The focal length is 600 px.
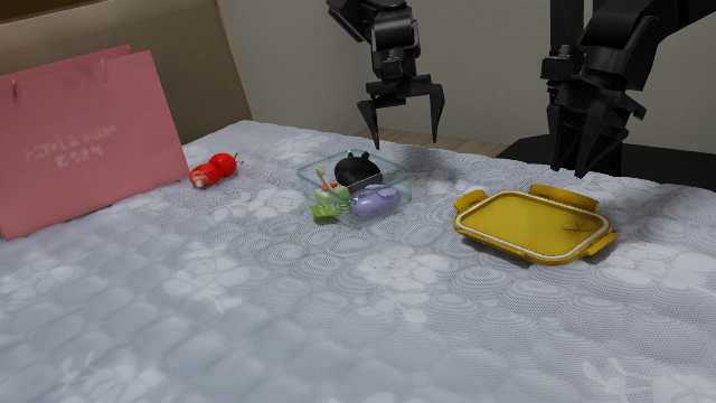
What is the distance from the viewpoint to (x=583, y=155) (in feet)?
2.304

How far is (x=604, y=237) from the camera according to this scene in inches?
29.96

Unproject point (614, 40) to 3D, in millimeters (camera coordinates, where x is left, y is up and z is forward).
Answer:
(-300, 188, 700)

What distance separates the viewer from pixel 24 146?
103.7 cm

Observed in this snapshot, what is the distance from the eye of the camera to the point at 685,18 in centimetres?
73.1

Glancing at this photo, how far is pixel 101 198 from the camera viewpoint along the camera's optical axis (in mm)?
1135

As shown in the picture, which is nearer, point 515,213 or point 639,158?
point 515,213

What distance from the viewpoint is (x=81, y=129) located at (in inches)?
42.62

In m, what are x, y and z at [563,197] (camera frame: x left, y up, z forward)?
(-0.299, 0.006, 0.870)

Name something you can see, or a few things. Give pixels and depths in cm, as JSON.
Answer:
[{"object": "pink paper shopping bag", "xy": [83, 146], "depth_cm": 109.2}, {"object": "yellow lunch box lid", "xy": [555, 222], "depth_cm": 83.2}, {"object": "black rounded toy", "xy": [352, 172], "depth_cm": 99.5}, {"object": "red keychain", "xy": [227, 167], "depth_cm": 117.4}]

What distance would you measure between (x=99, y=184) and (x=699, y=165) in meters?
1.407

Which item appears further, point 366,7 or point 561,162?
point 366,7

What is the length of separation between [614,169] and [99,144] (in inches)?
44.81

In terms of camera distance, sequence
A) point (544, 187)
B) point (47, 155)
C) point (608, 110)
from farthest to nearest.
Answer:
point (47, 155) > point (544, 187) > point (608, 110)

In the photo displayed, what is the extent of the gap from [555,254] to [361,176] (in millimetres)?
354

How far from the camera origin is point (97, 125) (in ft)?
3.602

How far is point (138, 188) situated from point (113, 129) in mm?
125

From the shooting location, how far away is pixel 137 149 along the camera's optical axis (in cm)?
114.9
